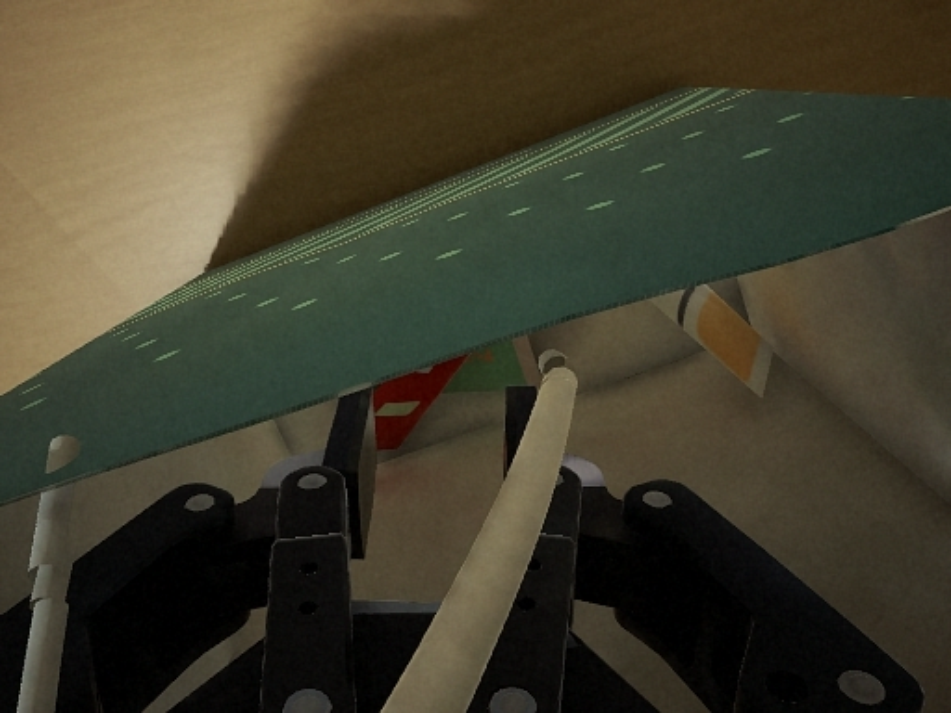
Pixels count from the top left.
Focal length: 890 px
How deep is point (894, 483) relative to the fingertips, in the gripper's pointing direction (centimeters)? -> About 2.0 centimeters, forward only.
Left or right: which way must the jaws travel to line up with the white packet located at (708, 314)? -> Right, as far as I can tell.
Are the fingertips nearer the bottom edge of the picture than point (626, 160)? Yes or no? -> Yes.
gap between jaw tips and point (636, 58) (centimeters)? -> The gap is 20.1 centimeters.
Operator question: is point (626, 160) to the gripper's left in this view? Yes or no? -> no
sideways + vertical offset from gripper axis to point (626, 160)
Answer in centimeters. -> The alignment correction needed for point (626, 160) in the gripper's own frame is 4.4 centimeters to the right and 5.4 centimeters up.
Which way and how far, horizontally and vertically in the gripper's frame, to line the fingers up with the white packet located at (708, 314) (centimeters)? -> Move 9.1 centimeters to the right and 2.0 centimeters down.
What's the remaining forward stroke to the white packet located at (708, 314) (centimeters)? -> About 11.0 centimeters, forward only.
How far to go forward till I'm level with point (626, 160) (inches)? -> Something like 1.2 inches.
